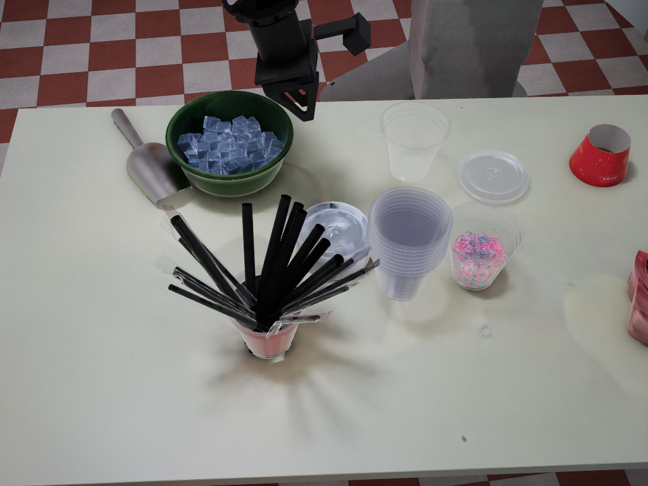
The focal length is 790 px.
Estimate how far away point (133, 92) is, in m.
2.346
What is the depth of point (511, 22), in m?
1.275
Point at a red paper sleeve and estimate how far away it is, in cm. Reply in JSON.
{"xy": [609, 173], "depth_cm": 110.6}
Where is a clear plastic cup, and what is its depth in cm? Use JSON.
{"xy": [420, 152], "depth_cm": 104.9}
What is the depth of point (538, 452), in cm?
86.9
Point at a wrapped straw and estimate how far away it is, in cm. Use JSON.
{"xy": [200, 292], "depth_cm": 82.7}
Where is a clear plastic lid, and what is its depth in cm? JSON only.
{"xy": [496, 172], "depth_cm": 112.0}
